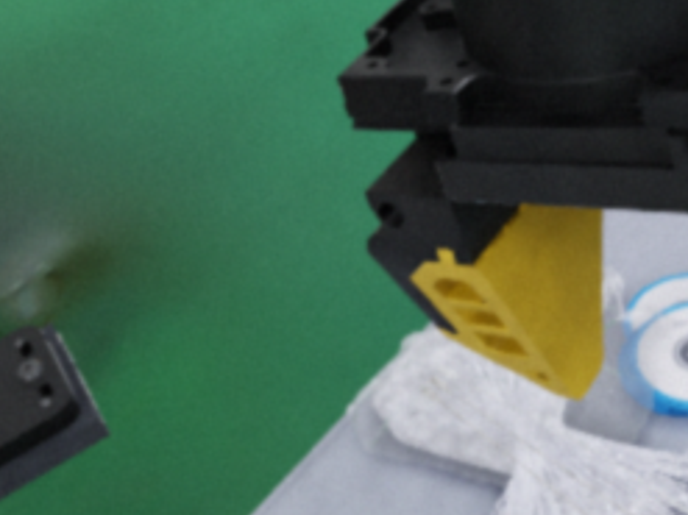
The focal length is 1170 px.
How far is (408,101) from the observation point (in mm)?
213

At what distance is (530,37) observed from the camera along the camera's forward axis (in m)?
0.188

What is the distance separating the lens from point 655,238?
0.516 metres

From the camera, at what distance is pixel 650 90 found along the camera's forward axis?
17.8cm

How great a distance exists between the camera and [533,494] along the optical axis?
0.420 meters

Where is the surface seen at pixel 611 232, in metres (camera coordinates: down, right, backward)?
(-0.011, 0.121, -0.527)

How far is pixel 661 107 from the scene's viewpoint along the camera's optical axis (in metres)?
0.177

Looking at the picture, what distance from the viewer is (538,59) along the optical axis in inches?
7.46

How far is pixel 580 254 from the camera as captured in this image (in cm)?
26.2

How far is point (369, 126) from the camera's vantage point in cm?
22.3
